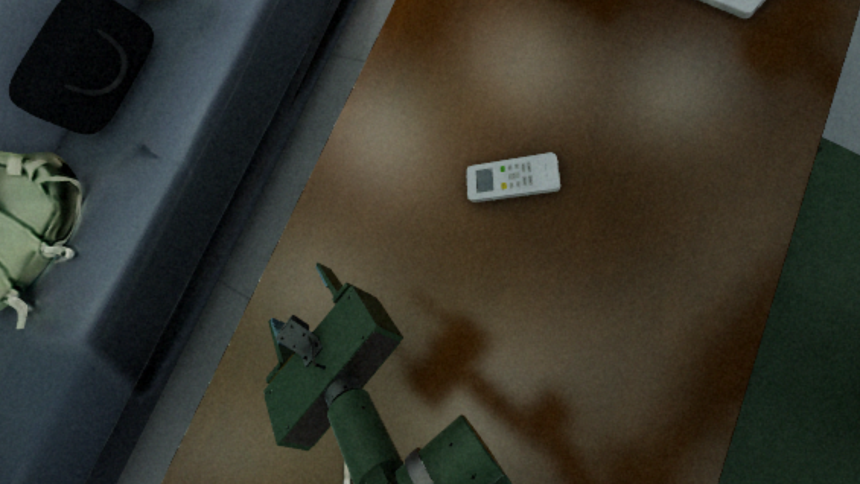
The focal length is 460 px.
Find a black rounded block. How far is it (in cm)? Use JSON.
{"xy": [87, 46], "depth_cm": 114.4}
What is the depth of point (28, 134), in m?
1.29
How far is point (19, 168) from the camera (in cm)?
114.6
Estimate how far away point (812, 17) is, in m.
0.59
